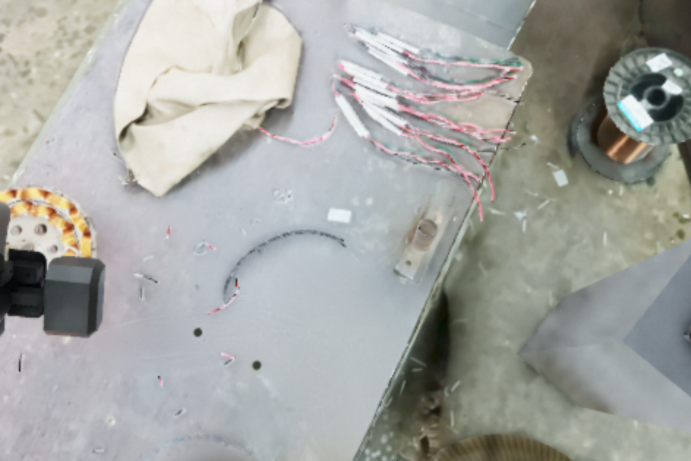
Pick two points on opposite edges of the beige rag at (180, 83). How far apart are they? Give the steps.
Actual size ≈ 19.3 cm
Endpoints: (118, 82), (294, 87)
Apparent size = √((294 - 118)² + (87 - 82)²) = 176 px
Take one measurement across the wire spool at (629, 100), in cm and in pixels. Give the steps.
Actual size ≈ 15.7 cm
Endpoints: (606, 77), (673, 144)
Apparent size = √((673 - 606)² + (144 - 77)²) = 95 px
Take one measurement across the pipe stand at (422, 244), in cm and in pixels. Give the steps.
Actual size ≈ 8.4 cm
Endpoints: (407, 279), (442, 203)
Apparent size = √((442 - 407)² + (279 - 203)²) = 84 px
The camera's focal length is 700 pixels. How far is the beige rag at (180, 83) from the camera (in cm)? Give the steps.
Distance = focal length × actual size / apparent size = 700 × 19.3 / 176 = 76.8 cm
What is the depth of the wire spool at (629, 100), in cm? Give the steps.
Distance = focal length × actual size / apparent size = 700 × 15.7 / 95 = 115.7 cm
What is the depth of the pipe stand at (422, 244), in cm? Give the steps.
Distance = focal length × actual size / apparent size = 700 × 8.4 / 84 = 70.0 cm
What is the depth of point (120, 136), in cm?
73.9
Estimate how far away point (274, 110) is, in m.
0.751
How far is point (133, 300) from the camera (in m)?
0.710
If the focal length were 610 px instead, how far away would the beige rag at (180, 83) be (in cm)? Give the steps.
Distance = focal length × actual size / apparent size = 610 × 19.3 / 176 = 66.9 cm
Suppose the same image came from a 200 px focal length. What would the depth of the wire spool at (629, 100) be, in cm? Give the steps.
Distance = focal length × actual size / apparent size = 200 × 15.7 / 95 = 33.1 cm
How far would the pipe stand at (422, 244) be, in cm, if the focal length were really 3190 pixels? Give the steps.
Distance = focal length × actual size / apparent size = 3190 × 8.4 / 84 = 319.0 cm
